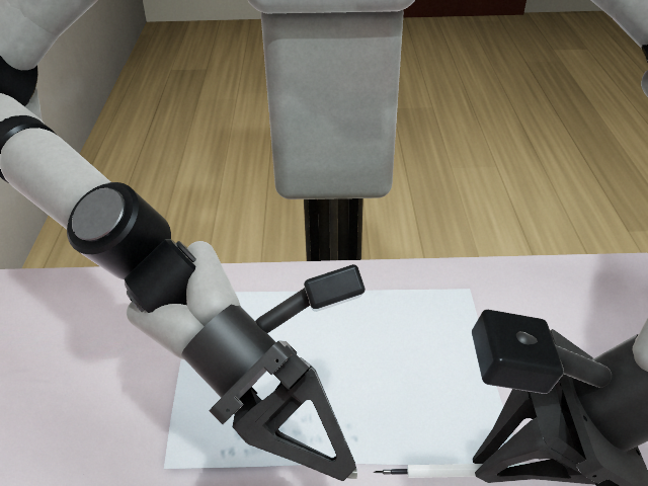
From the camera's viewpoint, the farther of the surface at (85,403) and the pen barrel @ (447,471) is the surface at (85,403).
The surface at (253,400) has a depth from the camera of 47.5 cm.
The picture puts the surface at (573,366) at a depth of 36.6 cm.
